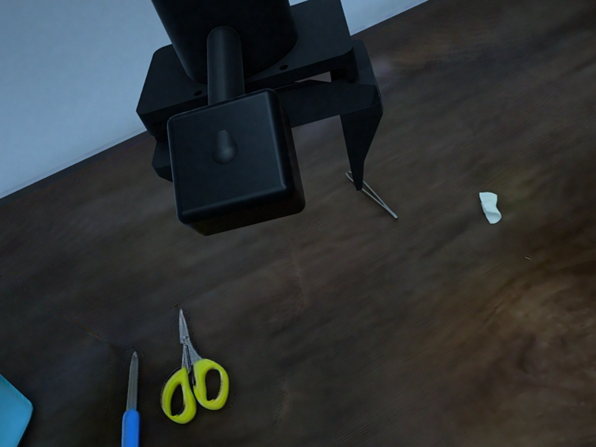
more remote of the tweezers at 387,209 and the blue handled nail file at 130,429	tweezers
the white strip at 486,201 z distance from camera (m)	0.415
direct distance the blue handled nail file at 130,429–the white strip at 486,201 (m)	0.325
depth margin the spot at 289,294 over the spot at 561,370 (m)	0.099
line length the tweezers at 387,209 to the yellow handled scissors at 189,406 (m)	0.223
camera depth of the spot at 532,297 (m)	0.354
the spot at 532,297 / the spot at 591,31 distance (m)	0.348
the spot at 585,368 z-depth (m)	0.313
